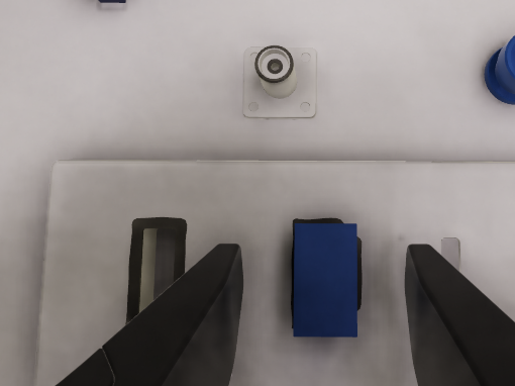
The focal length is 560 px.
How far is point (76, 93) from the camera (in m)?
0.137
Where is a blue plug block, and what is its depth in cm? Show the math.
Location: (326, 272)
Edges: (325, 223), (325, 337)
Apparent size = 337 - 223 = 114 px
Actual size ≈ 2.1 cm
Distance = focal length · actual size / apparent size = 560 · 2.1 / 114 = 10.3 cm
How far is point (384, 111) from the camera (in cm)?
13.6
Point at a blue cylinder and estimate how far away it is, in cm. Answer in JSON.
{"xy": [512, 66], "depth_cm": 12.3}
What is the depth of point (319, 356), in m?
0.120
